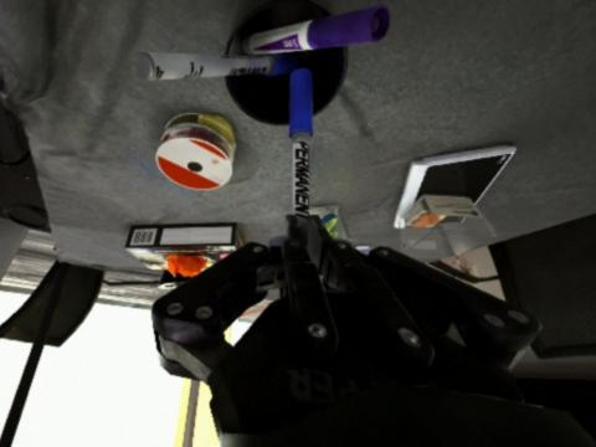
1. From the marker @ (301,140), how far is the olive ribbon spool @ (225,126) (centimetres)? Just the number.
18.3
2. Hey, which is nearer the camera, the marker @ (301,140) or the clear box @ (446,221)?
marker
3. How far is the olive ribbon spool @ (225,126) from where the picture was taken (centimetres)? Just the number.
31.5
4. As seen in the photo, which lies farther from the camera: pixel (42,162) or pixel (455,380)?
pixel (42,162)
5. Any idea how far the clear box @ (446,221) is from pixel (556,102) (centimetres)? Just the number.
17.5
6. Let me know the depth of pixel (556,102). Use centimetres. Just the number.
35.1
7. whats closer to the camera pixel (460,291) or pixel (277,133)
pixel (460,291)
